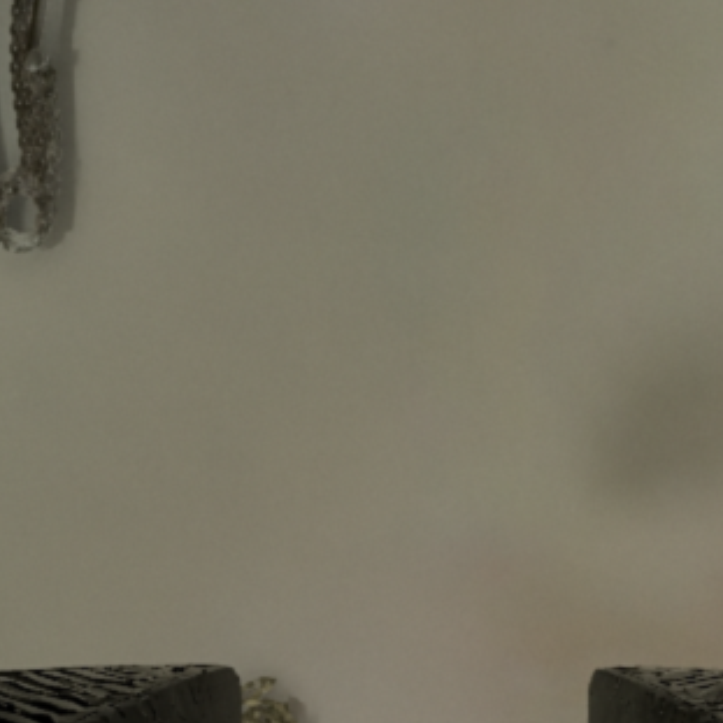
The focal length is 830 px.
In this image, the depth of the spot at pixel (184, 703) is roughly 8.1 centimeters.
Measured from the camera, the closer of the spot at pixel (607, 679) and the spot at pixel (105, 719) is the spot at pixel (105, 719).
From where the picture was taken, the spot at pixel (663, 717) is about 6.8 centimeters away.
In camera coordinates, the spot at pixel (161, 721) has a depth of 7.4 centimeters.
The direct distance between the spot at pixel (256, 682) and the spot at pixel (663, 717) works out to 13.6 centimeters.
